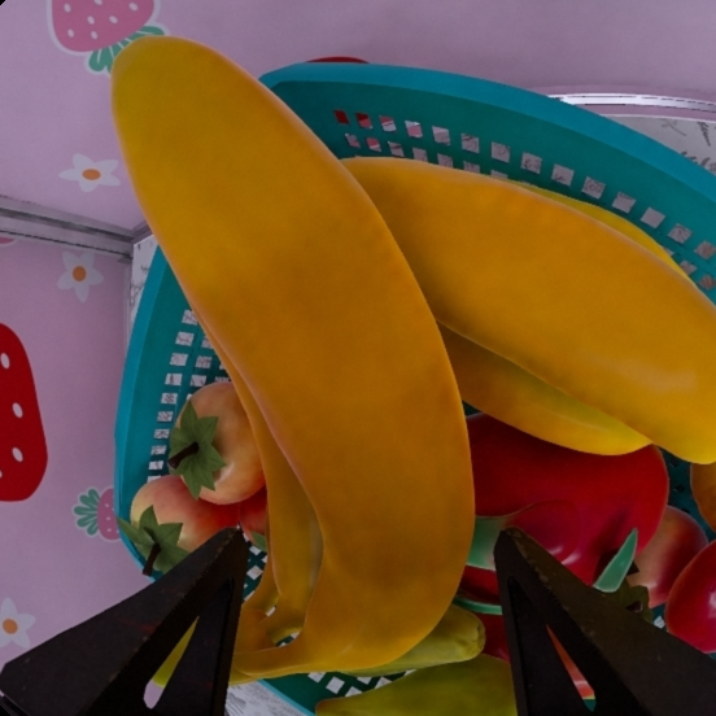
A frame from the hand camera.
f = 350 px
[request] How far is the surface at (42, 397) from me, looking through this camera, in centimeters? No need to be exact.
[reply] The surface at (42, 397) sits about 26cm away.
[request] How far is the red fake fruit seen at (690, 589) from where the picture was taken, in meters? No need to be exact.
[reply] The camera is 0.07m from the red fake fruit seen at (690, 589).
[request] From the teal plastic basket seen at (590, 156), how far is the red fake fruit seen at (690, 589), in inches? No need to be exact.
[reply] It's about 6in.
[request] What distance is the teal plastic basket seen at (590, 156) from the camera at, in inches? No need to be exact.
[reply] That's 3in.
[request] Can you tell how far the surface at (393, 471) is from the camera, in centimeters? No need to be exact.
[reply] I'd say 6cm.
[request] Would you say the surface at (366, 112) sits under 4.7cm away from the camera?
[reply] No.
